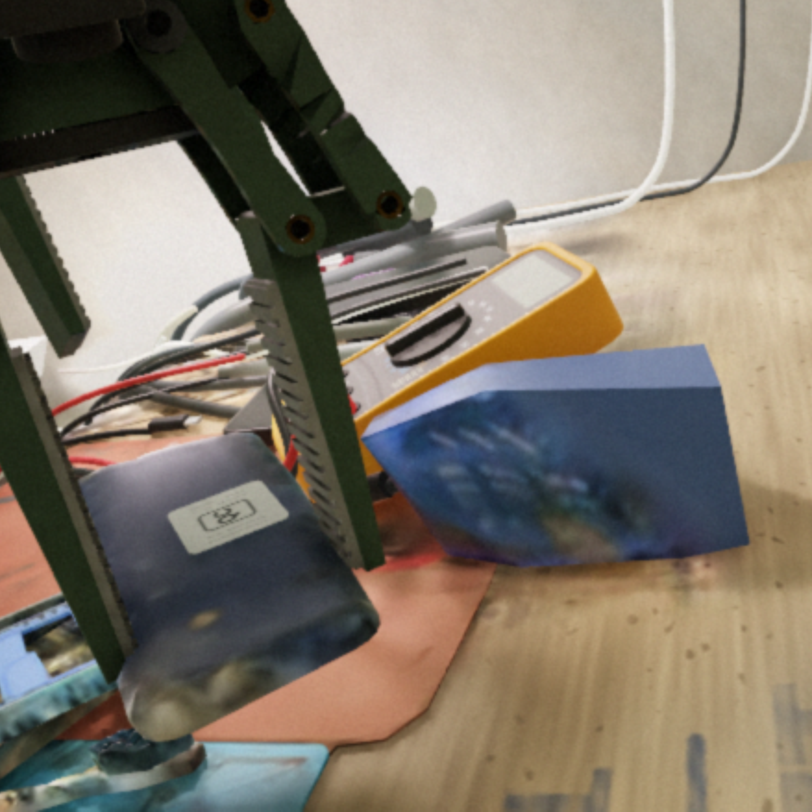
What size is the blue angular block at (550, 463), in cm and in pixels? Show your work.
True span ≈ 12.1 cm
Edges: (390, 478), (732, 447)
Apparent span = √((732 − 390)² + (478 − 447)²) = 343 px
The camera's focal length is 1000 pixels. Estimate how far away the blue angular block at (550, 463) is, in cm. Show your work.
Distance = focal length × true span ÷ apparent span = 1000 × 12.1 ÷ 343 = 35.3 cm
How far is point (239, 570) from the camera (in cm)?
22.8
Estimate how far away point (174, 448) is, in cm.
29.6
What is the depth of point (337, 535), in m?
0.23
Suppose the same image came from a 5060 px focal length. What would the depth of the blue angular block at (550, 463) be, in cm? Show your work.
Distance = focal length × true span ÷ apparent span = 5060 × 12.1 ÷ 343 = 178.5 cm
